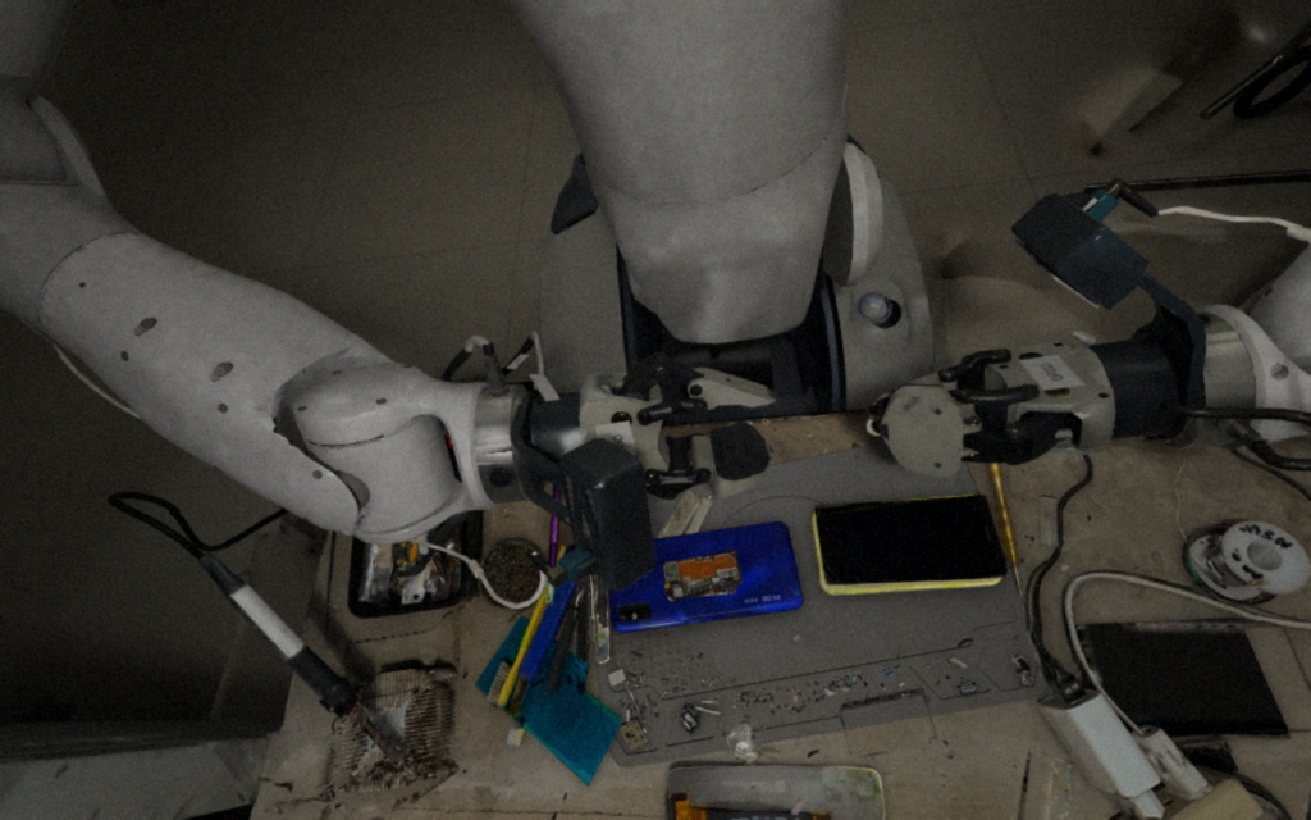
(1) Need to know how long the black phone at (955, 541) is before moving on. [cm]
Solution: 14.2
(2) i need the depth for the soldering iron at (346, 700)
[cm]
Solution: 41.5
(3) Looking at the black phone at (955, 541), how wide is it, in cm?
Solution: 6.8
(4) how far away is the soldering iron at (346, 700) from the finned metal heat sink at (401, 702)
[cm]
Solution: 7.8
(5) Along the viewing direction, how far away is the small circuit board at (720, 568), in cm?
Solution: 51.2
